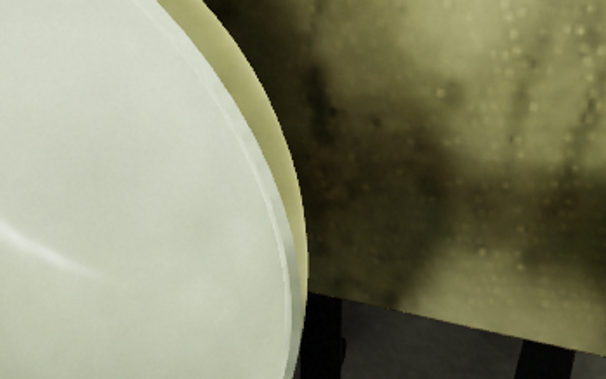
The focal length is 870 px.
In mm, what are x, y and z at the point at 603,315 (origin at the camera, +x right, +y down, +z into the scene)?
(66, 28, 188)

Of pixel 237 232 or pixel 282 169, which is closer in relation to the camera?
pixel 282 169

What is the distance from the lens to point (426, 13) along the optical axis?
16.9 centimetres

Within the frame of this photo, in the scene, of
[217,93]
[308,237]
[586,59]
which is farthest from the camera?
[308,237]

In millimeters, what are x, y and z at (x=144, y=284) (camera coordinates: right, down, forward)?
(-40, 24, 220)

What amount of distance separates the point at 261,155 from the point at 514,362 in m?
1.324

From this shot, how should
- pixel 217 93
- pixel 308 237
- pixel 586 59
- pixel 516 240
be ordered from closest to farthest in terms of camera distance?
pixel 217 93
pixel 586 59
pixel 516 240
pixel 308 237

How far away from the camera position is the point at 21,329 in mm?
227

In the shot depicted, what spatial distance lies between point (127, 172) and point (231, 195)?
0.095 ft

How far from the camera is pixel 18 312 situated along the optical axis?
0.228m

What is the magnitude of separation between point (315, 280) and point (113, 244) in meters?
0.052

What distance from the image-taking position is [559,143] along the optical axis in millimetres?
172

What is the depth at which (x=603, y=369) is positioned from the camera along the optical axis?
1.326 metres

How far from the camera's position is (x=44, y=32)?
19.6cm

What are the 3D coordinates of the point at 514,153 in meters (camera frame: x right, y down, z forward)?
(0.043, -0.007, 0.177)

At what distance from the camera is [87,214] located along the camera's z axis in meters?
0.220

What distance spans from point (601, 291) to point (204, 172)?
9.2 cm

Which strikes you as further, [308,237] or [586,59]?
[308,237]

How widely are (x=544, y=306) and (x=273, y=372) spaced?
0.214 feet

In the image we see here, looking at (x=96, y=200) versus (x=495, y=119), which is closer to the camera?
(x=495, y=119)

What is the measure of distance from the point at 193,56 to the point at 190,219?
8.1 centimetres

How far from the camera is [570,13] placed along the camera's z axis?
15.9 cm

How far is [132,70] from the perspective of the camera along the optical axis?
0.192 meters
